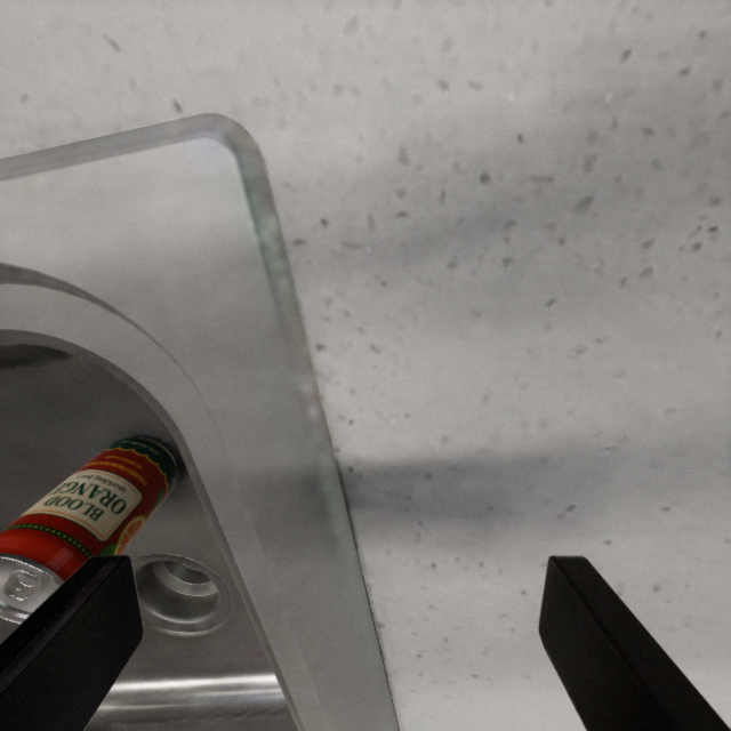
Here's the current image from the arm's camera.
**I want to know how far the surface at 450,287 is from the surface at 611,49. Round it.**
About 6 cm

**Give me the depth of the surface at 31,546. Round it.**
About 17 cm

**hey which is further back, the surface at 268,715 or the surface at 316,722**
The surface at 268,715

**Does the surface at 722,428 or the surface at 611,49 sit farther from the camera?**
The surface at 722,428

**Using depth, how far is the surface at 316,722 from the surface at 722,428? Round it.**
About 22 cm

